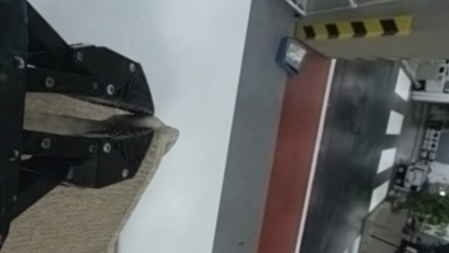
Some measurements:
Does the blue bin near (294, 58) surpass 0.5 m in width?

no

